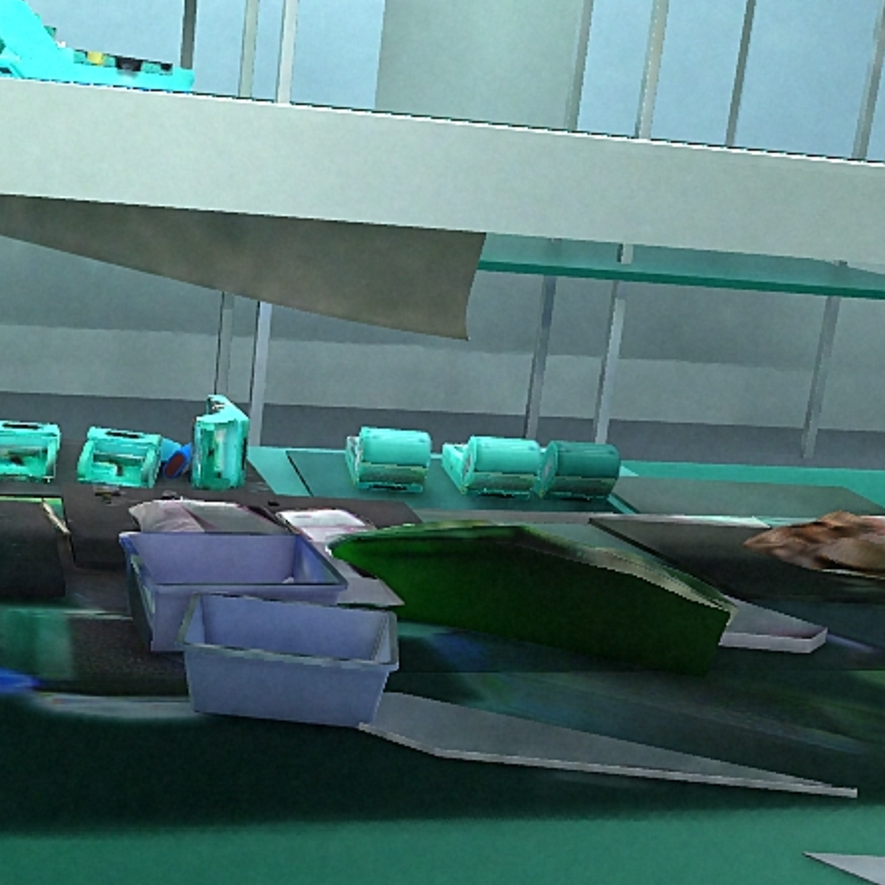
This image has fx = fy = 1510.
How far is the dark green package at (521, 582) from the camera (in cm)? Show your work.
Real size ≈ 32.8 cm
Edges: (327, 543), (726, 624)
Apparent size = √((726 − 327)² + (624 − 543)²) = 407 px
Distance = focal length × real size ÷ apparent size = 1510 × 32.8 ÷ 407 = 121.7 cm
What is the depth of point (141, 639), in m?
1.143
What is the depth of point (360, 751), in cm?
98.5
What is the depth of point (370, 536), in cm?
125.3
